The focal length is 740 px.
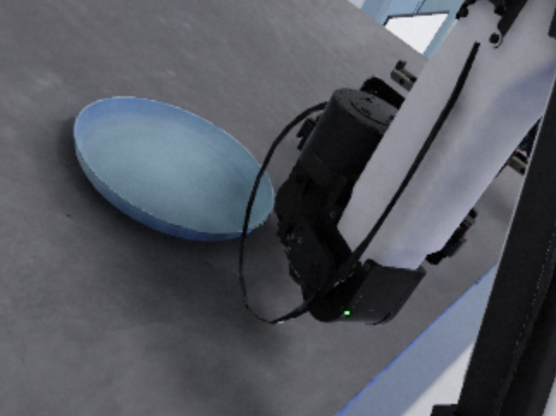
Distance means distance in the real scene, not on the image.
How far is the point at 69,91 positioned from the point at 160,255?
0.233 meters

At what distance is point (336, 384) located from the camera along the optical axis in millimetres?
581

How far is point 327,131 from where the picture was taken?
0.496 meters

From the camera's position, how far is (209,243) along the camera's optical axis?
650 mm

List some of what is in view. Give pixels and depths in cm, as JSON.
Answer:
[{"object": "blue plate", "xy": [121, 160], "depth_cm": 68.0}]

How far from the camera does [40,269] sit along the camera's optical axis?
52.9cm

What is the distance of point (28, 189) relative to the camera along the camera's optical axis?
1.944 ft

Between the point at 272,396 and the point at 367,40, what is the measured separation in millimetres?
915

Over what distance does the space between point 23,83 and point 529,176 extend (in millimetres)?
521

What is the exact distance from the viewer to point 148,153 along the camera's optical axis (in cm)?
71.0

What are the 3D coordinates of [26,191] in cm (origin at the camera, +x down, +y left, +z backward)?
(-1.2, 20.3, -59.0)

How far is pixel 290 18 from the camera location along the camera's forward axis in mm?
1231

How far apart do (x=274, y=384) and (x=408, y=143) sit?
218mm

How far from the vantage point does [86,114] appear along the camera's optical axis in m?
0.681

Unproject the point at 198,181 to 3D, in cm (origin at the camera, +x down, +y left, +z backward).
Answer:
(-2.4, 7.7, -71.3)
